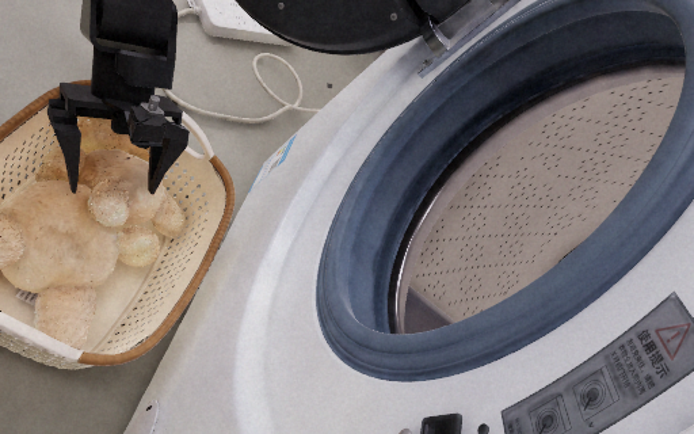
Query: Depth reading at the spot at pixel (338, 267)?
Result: Looks like 40.5 cm.
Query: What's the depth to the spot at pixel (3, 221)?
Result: About 47.7 cm from the camera.
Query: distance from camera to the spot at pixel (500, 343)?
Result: Roughly 22.4 cm from the viewpoint.
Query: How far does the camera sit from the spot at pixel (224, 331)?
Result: Somewhere near 45.9 cm.
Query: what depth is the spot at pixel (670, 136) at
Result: Around 21.6 cm.
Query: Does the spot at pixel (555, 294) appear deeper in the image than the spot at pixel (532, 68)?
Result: Nope
